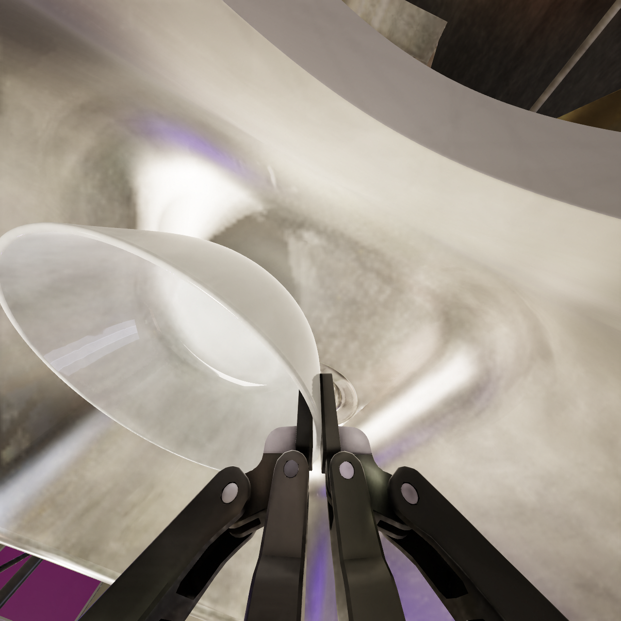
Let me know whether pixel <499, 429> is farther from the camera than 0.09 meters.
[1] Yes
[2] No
[1]
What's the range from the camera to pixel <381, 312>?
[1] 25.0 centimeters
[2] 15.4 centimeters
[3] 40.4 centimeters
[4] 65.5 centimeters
[2]
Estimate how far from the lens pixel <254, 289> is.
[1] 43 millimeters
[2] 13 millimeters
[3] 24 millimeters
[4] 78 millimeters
[4]
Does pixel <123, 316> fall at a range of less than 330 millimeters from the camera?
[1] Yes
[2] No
[1]
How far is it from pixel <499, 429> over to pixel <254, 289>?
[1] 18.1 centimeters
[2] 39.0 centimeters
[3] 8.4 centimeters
[1]
